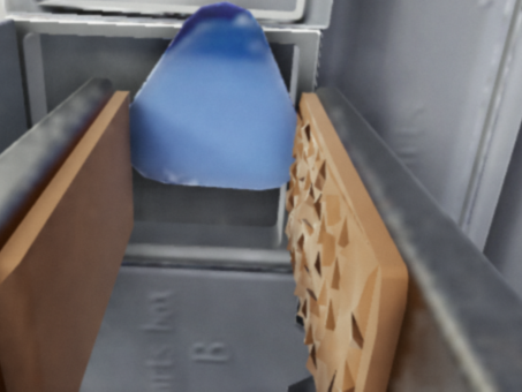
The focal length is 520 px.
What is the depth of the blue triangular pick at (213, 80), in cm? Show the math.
Actual size ≈ 2.9 cm
Opposite edges: (210, 186), (216, 2)
Size in pixels = √((216 − 210)² + (186 − 2)²) = 184 px
Distance = focal length × actual size / size in pixels = 520 × 2.9 / 184 = 8.2 cm
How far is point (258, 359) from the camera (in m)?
0.105
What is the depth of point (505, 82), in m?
0.088
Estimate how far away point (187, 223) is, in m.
0.104
